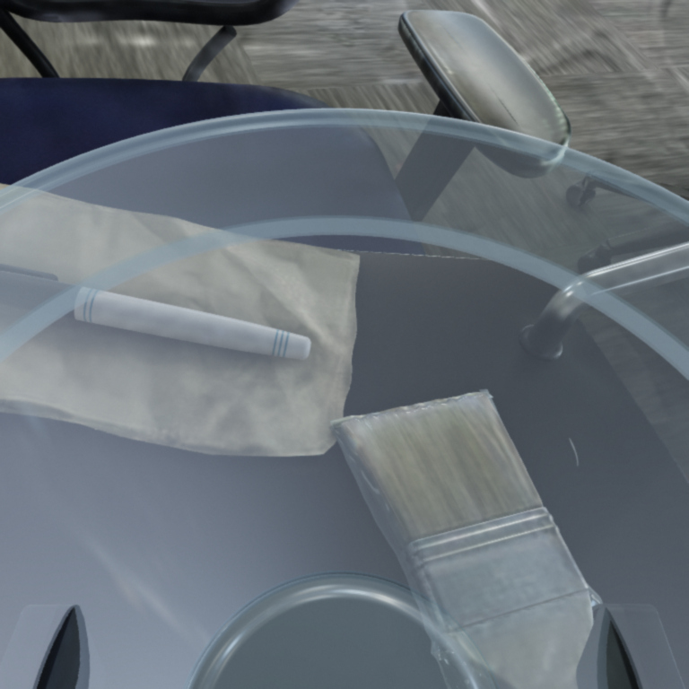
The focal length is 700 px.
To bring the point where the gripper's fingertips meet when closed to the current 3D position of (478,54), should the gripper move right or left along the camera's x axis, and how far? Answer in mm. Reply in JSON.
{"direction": "right", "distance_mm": 127}

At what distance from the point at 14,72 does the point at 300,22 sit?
0.74 m

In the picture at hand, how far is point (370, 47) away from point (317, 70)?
21.1 centimetres

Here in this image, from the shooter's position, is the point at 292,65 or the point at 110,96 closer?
the point at 110,96

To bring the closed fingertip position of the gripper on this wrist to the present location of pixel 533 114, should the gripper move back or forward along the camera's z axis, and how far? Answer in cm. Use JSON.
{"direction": "forward", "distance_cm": 48.3}

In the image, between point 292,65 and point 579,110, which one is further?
point 579,110

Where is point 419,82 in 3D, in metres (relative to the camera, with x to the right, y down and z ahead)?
(0.190, -0.665, 1.791)

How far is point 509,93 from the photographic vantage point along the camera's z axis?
0.62 m

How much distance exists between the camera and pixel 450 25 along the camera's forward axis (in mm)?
703

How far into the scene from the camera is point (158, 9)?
0.80 metres

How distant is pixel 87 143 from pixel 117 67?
104.4cm

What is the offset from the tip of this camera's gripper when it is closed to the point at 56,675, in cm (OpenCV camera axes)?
(-3.7, 0.5, -2.1)

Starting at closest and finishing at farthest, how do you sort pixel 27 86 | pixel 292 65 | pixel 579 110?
pixel 27 86
pixel 292 65
pixel 579 110

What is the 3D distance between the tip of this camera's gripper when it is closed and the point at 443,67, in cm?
58.9

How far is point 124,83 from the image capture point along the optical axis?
760 millimetres

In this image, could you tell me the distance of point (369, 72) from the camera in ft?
5.84

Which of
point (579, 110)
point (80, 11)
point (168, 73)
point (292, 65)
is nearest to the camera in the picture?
point (80, 11)

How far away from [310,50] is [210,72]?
29.0 cm

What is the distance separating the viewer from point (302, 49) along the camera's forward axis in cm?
179.1

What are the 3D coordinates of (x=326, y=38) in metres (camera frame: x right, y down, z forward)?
(-0.048, -0.803, 1.848)

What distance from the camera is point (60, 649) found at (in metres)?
0.09

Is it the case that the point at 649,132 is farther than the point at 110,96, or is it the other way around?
the point at 649,132

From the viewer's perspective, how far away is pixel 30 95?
72.1 centimetres

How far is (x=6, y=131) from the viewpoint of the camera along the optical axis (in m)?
0.68

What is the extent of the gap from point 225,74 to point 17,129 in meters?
1.07

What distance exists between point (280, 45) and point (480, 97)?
4.364ft

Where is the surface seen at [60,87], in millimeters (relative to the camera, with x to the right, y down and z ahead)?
(-297, -269, 738)
